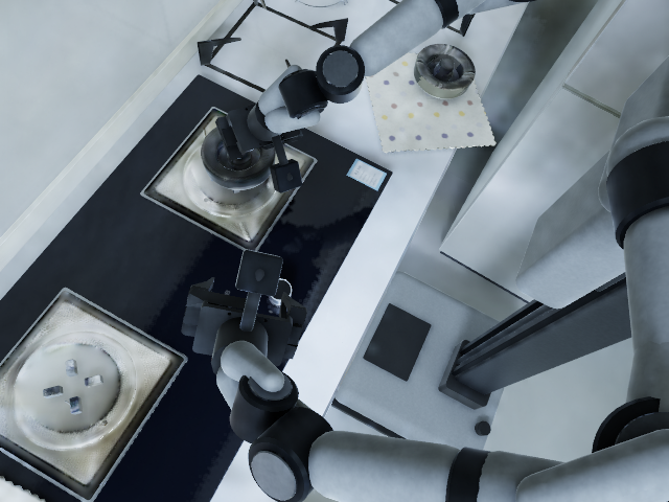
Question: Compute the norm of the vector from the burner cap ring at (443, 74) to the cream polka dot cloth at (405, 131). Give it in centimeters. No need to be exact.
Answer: 15

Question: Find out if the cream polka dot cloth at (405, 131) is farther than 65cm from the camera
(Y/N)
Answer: Y

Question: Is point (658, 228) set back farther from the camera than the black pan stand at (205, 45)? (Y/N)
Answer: N

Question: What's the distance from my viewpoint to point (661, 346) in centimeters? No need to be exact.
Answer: 34

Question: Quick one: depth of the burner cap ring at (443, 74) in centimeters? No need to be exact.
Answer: 106

